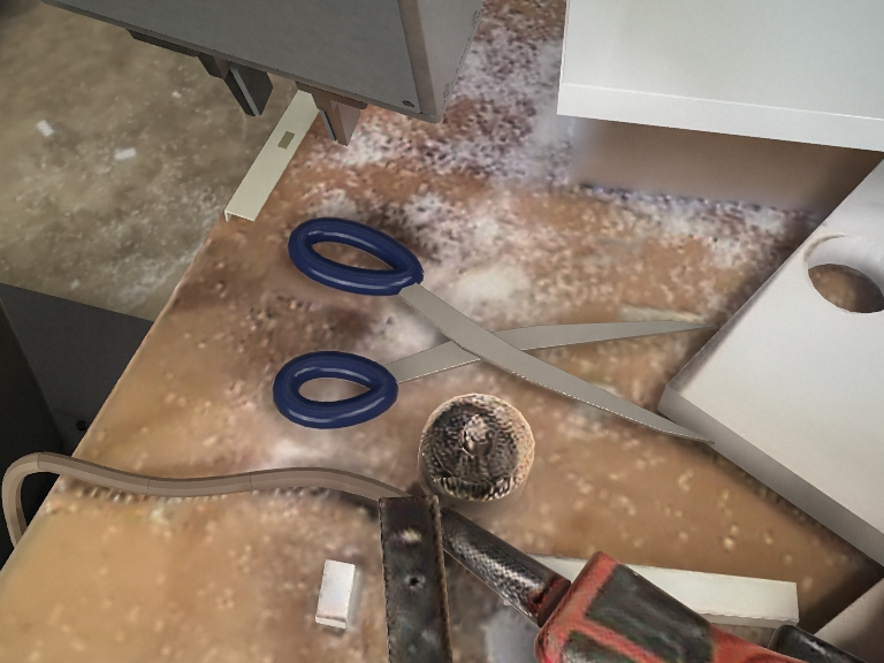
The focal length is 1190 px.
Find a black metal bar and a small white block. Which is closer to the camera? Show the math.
Black metal bar: pixel (420, 620), depth ≈ 33.8 cm
Small white block: pixel (336, 614), depth ≈ 38.4 cm
Depths: 33.8 < 38.4
Answer: black metal bar
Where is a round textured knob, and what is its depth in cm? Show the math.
Pixel: (485, 462)
Opposite edges: (421, 437), (528, 474)
Span in pixels = √((528 − 421)² + (474 − 437)²) = 113 px
Physical span ≈ 3.8 cm
Distance = focal length × physical span / span in pixels = 1190 × 3.8 / 113 = 40.0 cm
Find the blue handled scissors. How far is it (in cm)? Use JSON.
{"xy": [472, 348], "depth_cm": 43.8}
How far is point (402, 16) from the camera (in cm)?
32.8
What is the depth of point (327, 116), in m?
0.467
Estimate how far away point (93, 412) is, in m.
1.273
